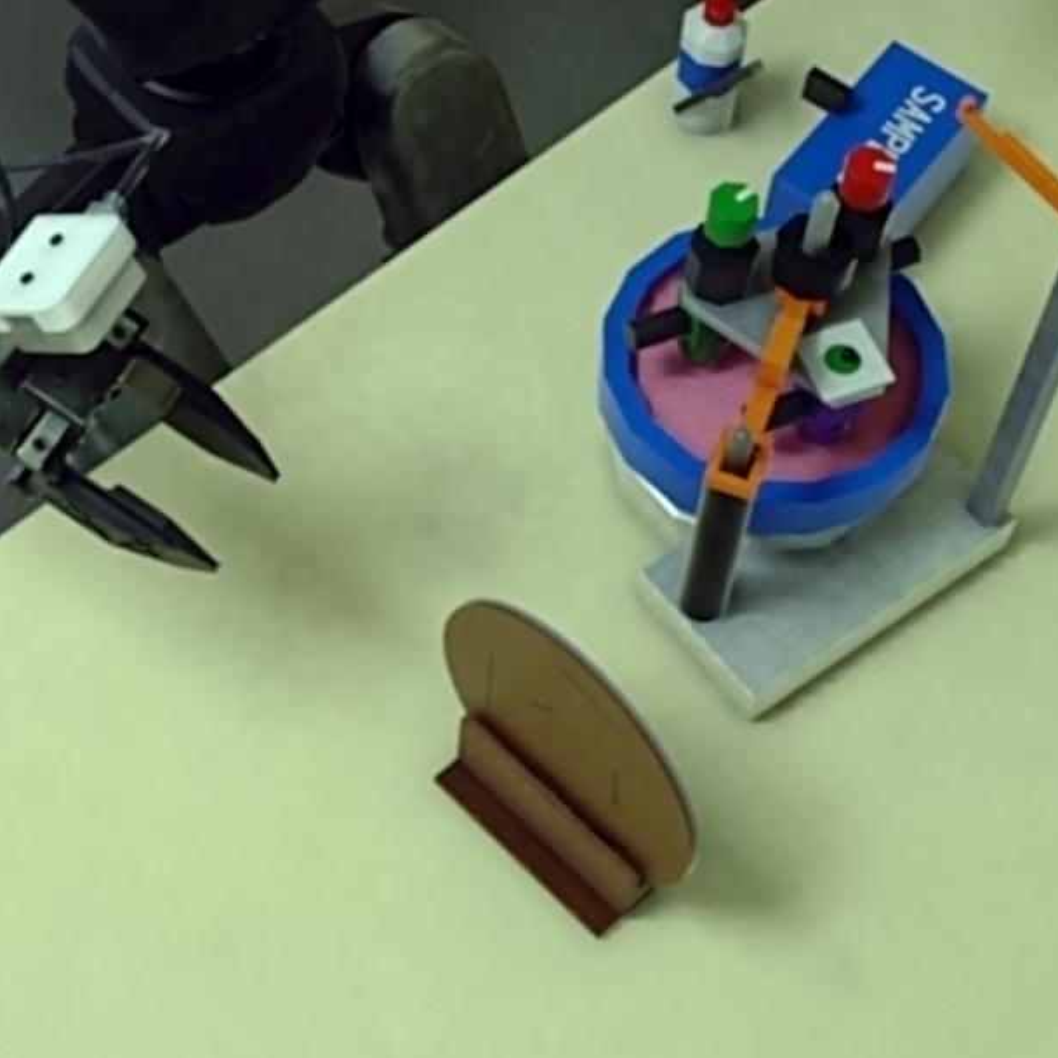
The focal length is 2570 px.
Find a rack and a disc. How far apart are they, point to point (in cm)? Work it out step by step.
Rack: at (603, 895), depth ≈ 111.2 cm
Disc: at (482, 654), depth ≈ 106.8 cm
Offset in the image plane ≈ 11.6 cm
Depth offset = 111.2 - 106.8 = 4.4 cm
Straight-line distance = √(offset in the image plane² + depth offset²) = √(11.6² + 4.4²) = 12.4 cm
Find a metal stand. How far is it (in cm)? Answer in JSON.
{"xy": [820, 605], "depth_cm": 117.7}
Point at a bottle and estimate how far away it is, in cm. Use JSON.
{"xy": [721, 63], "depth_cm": 129.1}
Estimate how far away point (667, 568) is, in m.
1.178
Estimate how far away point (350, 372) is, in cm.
124.4
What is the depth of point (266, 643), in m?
1.166
